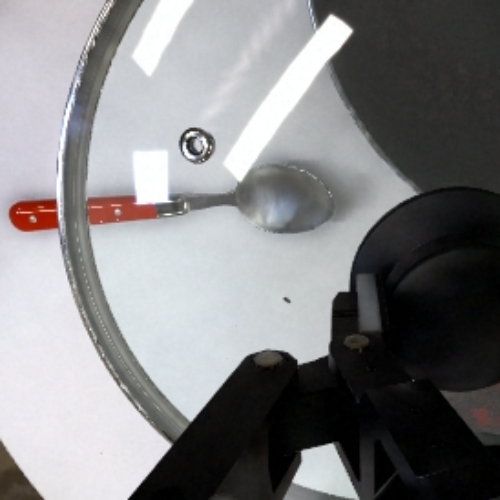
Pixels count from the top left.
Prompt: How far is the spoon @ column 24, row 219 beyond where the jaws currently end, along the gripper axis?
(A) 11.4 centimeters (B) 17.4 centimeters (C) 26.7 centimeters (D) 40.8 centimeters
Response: B

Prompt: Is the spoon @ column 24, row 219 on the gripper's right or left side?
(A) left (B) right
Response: A

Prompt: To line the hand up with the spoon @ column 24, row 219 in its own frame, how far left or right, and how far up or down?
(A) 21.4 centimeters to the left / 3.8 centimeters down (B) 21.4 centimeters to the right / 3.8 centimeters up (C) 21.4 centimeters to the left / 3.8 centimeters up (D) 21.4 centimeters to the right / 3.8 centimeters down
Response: A

